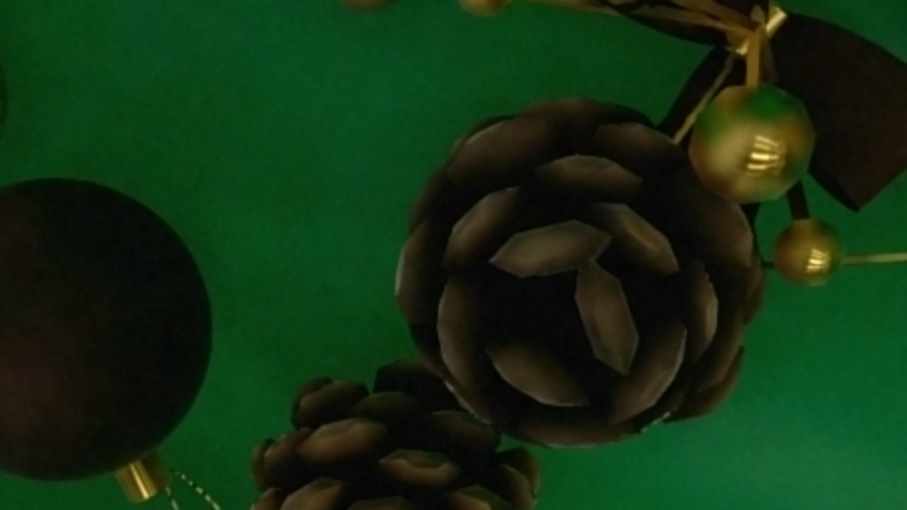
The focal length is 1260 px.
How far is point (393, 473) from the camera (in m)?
0.15
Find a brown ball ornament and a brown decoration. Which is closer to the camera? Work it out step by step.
Brown ball ornament: at (1, 349), depth ~ 14.6 cm
Brown decoration: at (617, 223), depth ~ 11.6 cm
Compare the depths: 11.6 < 14.6
Closer: brown decoration
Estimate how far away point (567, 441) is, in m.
0.12
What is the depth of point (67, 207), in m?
0.15
